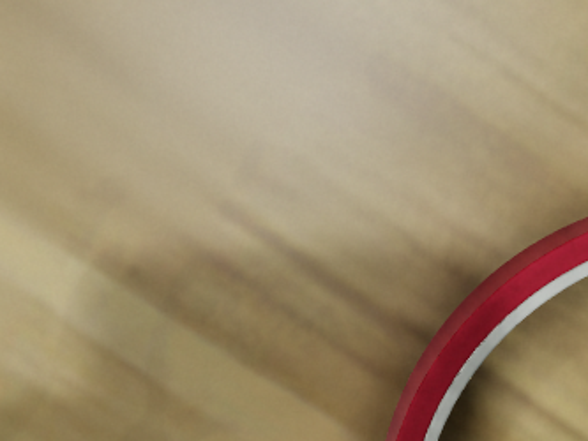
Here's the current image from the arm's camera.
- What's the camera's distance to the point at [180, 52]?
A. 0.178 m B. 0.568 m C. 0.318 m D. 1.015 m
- A
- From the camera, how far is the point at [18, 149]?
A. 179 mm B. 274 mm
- A
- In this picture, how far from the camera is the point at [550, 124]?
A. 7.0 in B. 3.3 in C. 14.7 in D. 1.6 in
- A
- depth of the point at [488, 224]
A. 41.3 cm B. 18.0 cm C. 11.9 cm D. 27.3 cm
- B
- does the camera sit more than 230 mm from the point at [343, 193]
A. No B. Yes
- A
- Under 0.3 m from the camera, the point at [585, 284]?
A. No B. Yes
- B
